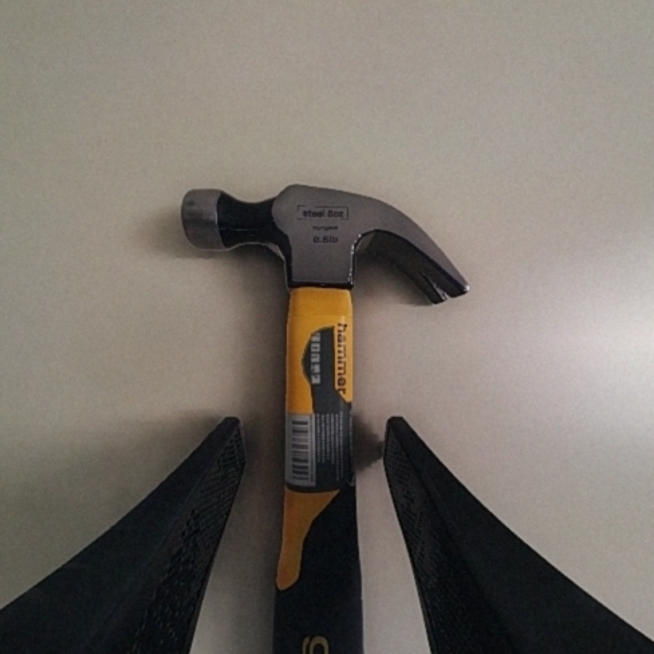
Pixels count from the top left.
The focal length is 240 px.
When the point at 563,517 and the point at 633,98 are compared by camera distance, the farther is the point at 633,98.
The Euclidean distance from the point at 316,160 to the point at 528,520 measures 7.2 inches.
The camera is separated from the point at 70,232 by 4.2 inches.
